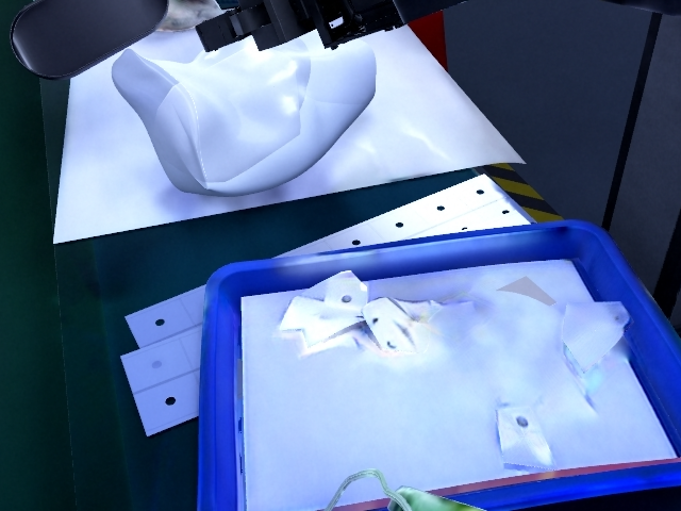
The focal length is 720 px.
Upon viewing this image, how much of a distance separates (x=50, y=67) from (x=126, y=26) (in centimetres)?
9.4

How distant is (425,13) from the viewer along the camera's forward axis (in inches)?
18.05

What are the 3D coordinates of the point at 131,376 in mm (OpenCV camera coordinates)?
(-165, 95, 562)

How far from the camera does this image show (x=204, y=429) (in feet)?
1.587

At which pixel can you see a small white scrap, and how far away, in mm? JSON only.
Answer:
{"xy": [522, 451], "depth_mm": 472}

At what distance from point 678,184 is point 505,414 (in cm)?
49.0

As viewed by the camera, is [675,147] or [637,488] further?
[675,147]

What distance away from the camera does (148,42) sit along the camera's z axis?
3.404 ft

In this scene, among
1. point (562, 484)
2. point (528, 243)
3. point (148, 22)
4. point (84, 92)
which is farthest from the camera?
point (84, 92)

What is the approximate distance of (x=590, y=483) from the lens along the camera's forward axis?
0.430 metres

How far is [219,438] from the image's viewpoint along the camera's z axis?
0.485 meters

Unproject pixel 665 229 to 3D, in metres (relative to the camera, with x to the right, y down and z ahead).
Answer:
(0.401, -0.032, 0.887)

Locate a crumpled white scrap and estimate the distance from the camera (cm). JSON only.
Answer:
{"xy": [408, 335], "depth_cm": 55.5}

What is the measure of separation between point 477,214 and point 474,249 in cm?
8.9

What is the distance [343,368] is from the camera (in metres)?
0.540

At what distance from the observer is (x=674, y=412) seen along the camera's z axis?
49.8 centimetres

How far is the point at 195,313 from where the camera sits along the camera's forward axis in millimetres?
613

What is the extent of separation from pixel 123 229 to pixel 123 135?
183 millimetres

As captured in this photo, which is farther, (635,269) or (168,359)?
(635,269)
